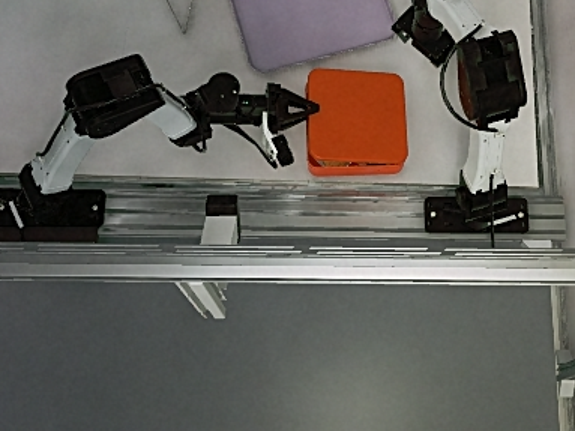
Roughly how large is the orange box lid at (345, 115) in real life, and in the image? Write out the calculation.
Physical size ≈ 18.9 cm
Endpoints: (308, 115), (404, 115)
Apparent size = 404 − 308 = 96 px
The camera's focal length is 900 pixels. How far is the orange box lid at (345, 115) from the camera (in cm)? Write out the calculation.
Distance = focal length × physical size / apparent size = 900 × 18.9 / 96 = 177.2 cm
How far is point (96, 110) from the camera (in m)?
1.375
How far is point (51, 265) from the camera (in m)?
0.727
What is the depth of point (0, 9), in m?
1.832
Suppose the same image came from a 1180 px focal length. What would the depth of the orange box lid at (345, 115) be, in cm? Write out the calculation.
Distance = focal length × physical size / apparent size = 1180 × 18.9 / 96 = 232.3 cm
